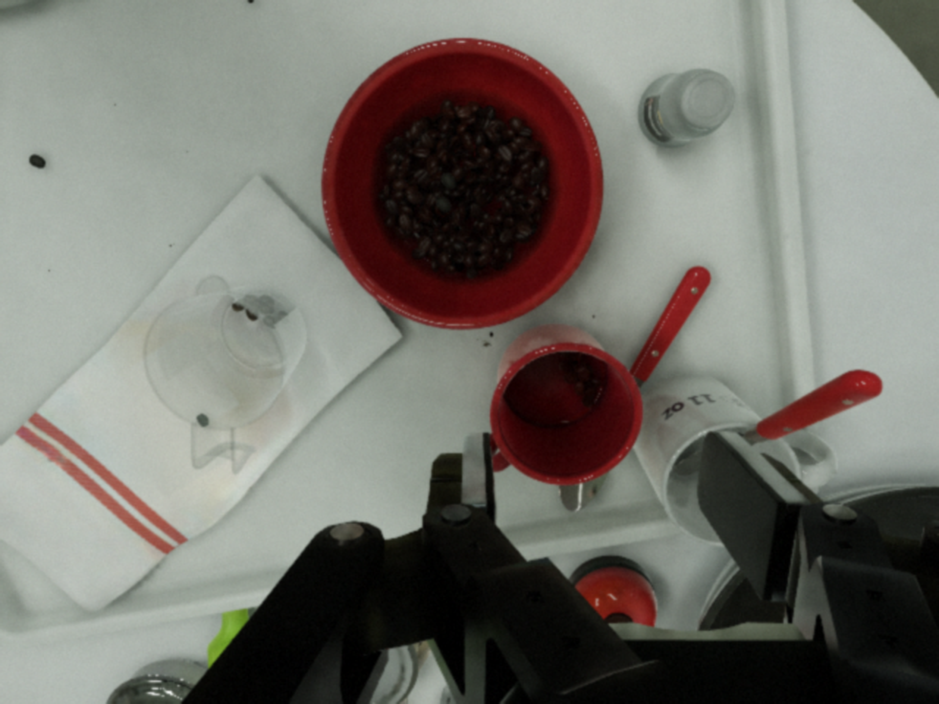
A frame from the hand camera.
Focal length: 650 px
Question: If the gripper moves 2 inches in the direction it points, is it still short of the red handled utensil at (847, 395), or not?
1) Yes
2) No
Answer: 1

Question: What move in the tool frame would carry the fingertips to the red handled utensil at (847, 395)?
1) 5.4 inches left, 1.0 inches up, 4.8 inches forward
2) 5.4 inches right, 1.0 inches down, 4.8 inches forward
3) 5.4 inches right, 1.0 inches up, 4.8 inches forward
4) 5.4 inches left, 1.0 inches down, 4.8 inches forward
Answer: 2

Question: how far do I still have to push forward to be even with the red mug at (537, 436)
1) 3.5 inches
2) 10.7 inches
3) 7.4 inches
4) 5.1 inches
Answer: 2

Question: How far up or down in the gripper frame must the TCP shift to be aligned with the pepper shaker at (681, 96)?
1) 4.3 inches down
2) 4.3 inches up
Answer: 2

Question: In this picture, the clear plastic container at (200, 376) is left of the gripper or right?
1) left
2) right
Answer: 1

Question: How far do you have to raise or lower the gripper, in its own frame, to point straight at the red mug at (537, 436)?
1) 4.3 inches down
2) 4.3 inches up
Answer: 1

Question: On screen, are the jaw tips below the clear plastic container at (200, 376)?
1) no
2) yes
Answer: 2

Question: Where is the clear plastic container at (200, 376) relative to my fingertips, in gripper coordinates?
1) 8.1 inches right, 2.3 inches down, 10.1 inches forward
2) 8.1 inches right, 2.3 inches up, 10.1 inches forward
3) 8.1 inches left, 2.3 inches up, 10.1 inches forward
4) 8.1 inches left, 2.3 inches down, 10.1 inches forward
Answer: 4

